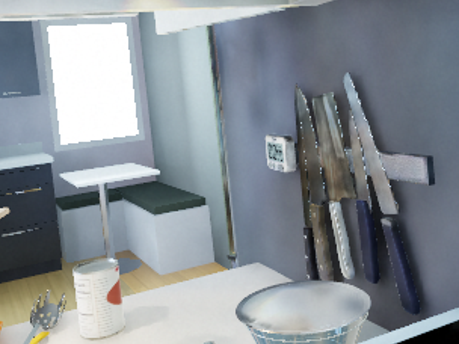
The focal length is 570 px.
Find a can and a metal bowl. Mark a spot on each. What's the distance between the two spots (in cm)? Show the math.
Can: at (103, 273), depth ~ 93.0 cm
Metal bowl: at (314, 313), depth ~ 73.9 cm
Gap across the image ~ 32.3 cm
Depth gap = 93.0 - 73.9 = 19.1 cm
Total distance = sqrt(gap across the image**2 + depth gap**2) = sqrt(32.3**2 + 19.1**2) = 37.5 cm
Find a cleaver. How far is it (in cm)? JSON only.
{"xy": [337, 171], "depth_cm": 90.2}
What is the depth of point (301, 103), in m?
0.974
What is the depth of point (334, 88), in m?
0.911
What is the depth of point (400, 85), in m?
0.768
